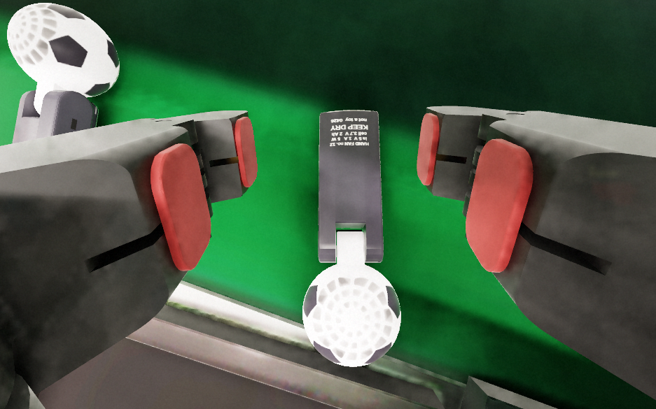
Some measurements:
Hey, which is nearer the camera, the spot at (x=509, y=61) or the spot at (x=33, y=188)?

the spot at (x=33, y=188)

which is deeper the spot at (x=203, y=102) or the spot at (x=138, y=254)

the spot at (x=203, y=102)

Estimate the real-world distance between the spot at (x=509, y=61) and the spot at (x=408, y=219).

16.1 centimetres

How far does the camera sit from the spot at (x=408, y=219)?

22.5 centimetres

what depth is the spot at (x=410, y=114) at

23.7 centimetres

